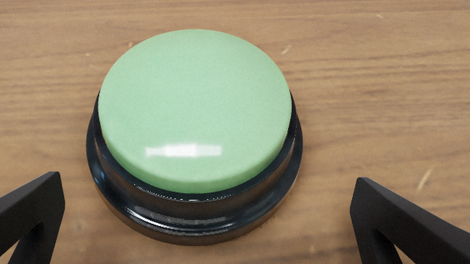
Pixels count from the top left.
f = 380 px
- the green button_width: 0.086 m
